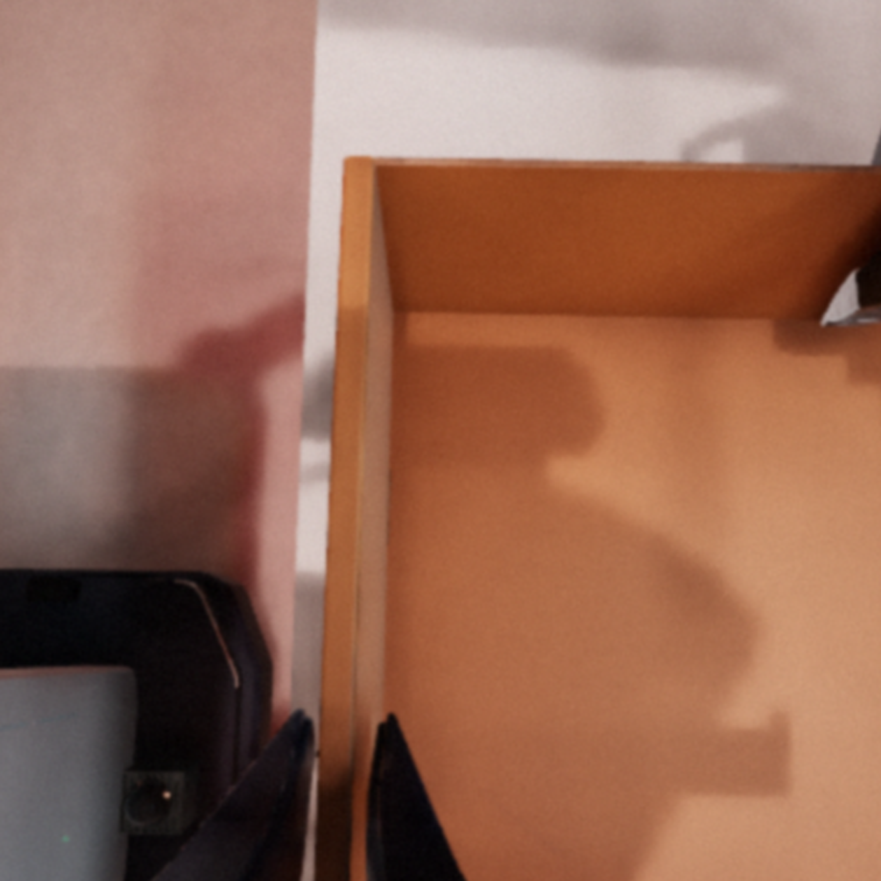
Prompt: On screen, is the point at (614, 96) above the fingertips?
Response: Yes.

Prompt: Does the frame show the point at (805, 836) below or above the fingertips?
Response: In the frame, the point at (805, 836) is below the fingertips.

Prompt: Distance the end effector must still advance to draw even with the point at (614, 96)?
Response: 0.157 meters along the approach axis.

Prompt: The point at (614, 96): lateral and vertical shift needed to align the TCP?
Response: 0.074 meters right and 0.112 meters up.

